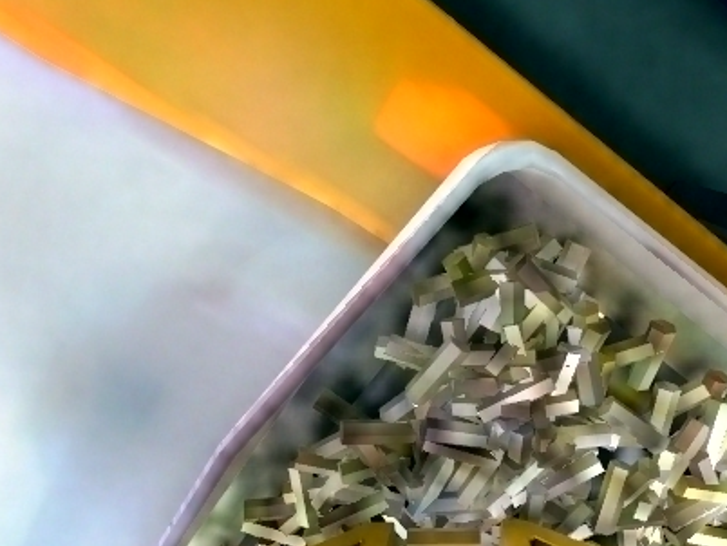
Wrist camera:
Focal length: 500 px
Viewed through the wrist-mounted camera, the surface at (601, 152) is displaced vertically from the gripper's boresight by 6.5 centimetres up.
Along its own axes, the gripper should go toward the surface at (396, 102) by 0.9 centimetres to the left and 7.2 centimetres up.
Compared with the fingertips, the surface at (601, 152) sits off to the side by 2.4 centimetres to the right.
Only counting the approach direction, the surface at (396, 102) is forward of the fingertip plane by 1.7 centimetres.
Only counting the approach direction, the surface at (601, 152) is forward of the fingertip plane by 1.9 centimetres.
